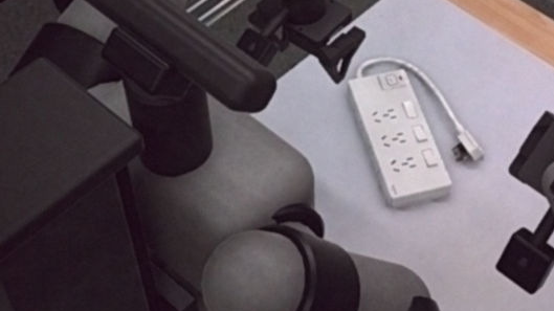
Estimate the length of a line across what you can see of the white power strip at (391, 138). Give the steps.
Real size ≈ 8.9 cm
Edge pixels: (367, 147), (427, 125)
Size in pixels = √((427 - 367)² + (147 - 125)²) = 64 px
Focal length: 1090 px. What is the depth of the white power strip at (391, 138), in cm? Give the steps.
Depth = focal length · real size / size in pixels = 1090 · 8.9 / 64 = 151.6 cm
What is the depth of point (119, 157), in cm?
73.2
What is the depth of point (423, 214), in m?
1.454
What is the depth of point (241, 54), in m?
0.774
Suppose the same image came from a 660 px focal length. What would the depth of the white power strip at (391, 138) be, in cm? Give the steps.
Depth = focal length · real size / size in pixels = 660 · 8.9 / 64 = 91.8 cm
